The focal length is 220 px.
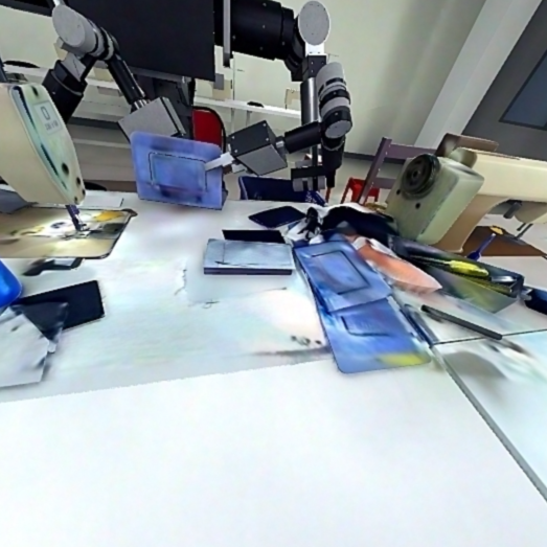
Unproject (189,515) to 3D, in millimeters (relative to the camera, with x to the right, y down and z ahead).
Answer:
(-70, 201, 180)

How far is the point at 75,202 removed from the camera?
38.0 centimetres

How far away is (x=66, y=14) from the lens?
1.365 ft

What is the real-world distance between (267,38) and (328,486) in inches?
38.68

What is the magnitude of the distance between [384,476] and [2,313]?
1.622ft

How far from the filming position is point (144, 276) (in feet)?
1.219

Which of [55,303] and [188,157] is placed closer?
[55,303]

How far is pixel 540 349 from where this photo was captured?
1.225ft

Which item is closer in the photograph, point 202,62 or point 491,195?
point 491,195

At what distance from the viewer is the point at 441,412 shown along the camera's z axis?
270mm

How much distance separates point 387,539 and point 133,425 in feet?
0.831

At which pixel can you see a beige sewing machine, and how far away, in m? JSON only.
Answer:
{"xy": [31, 156], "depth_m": 0.312}

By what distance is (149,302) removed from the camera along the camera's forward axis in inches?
13.11

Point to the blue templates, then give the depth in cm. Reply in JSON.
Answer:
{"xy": [325, 265], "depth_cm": 44.9}

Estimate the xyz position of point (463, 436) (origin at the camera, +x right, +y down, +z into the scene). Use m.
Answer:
(0.224, 0.193, 0.253)

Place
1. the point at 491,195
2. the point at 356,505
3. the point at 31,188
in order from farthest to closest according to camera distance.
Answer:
the point at 491,195
the point at 31,188
the point at 356,505

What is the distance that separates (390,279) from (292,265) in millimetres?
202

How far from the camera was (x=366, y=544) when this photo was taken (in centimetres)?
18.0

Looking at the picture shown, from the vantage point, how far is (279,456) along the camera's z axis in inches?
8.52
